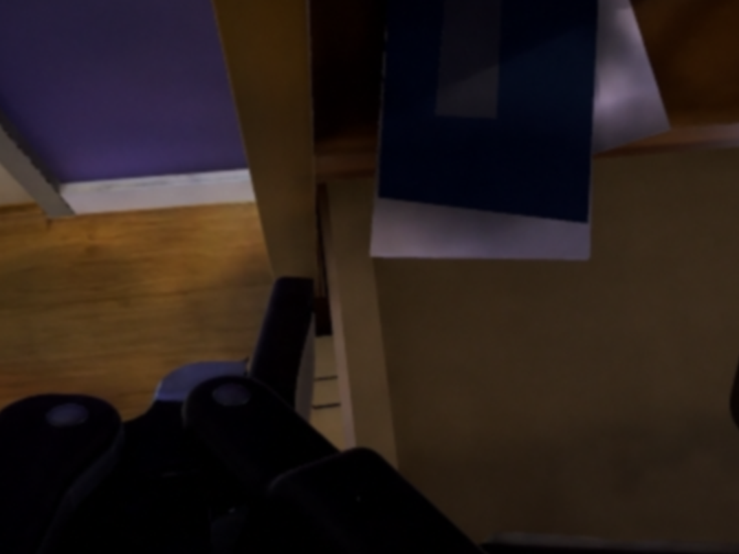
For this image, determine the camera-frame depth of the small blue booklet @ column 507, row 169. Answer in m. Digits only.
0.217

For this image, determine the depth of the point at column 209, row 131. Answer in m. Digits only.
1.175

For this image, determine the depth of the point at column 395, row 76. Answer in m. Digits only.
0.222

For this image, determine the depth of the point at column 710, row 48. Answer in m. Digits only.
0.233

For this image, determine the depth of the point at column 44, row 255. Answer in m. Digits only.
1.342

